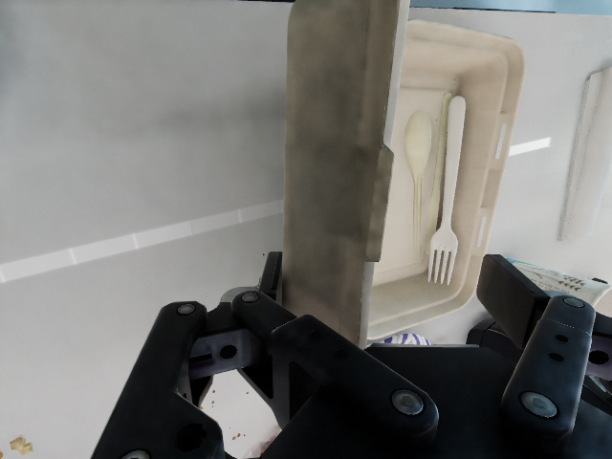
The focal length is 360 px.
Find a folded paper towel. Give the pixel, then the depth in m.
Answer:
(591, 171), 0.480 m

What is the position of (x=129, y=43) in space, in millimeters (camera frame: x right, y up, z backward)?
(-95, 100, -192)

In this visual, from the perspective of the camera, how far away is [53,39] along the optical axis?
0.578 ft

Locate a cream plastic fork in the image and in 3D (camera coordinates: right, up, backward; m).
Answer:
(439, 242), at (0.130, -0.013, -0.348)

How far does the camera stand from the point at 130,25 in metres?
0.19

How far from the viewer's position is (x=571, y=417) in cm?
6.7

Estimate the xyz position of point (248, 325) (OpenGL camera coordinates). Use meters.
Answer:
(-0.017, -0.028, -0.103)

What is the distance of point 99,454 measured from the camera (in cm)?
6.3

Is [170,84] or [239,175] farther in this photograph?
[239,175]

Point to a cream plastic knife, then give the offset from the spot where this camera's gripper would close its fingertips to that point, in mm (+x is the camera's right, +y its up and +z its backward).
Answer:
(429,225), offset (90, 18, -187)

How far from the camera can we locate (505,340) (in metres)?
0.42

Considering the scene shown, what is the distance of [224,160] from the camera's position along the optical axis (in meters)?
0.24

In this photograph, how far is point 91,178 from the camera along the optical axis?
0.20 meters

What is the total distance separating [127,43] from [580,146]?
0.52 m

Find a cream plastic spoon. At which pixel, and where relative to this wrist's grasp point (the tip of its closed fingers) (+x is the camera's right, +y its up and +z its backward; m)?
[418,156], offset (0.064, 0.078, -0.143)

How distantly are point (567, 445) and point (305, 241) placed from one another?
0.264 ft

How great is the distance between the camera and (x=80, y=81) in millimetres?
187

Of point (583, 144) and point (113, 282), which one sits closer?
point (113, 282)

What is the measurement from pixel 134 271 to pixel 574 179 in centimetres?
53.8

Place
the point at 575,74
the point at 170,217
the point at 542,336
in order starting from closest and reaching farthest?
the point at 542,336 < the point at 170,217 < the point at 575,74
